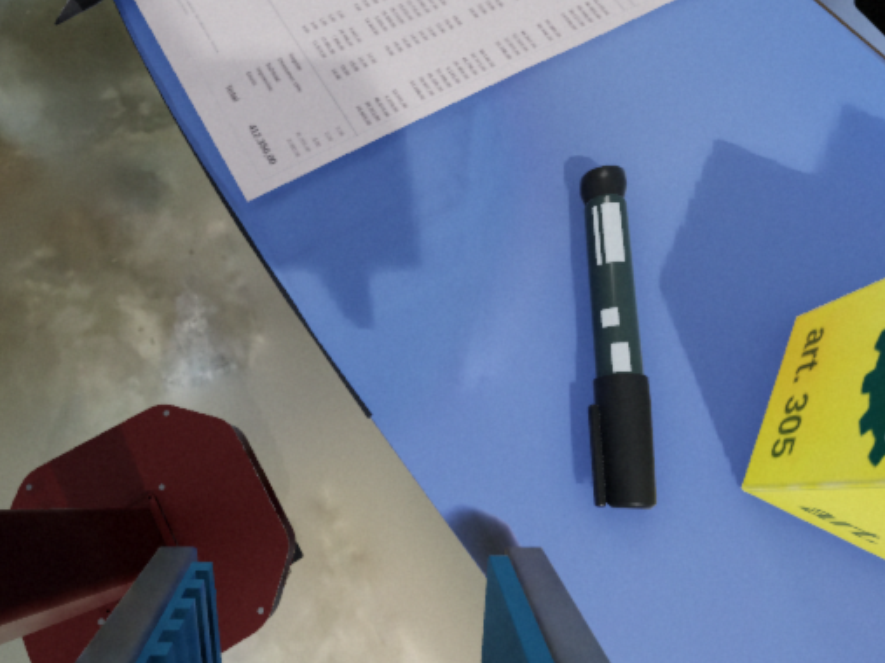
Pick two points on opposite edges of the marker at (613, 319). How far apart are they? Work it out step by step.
Physical size: about 13.0 cm
Edge pixels: (605, 165), (625, 509)
Size in the image = sqrt((625 - 605)^2 + (509 - 165)^2) = 345 px
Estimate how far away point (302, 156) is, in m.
0.215
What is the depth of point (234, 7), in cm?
23.6
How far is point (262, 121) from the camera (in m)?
0.220
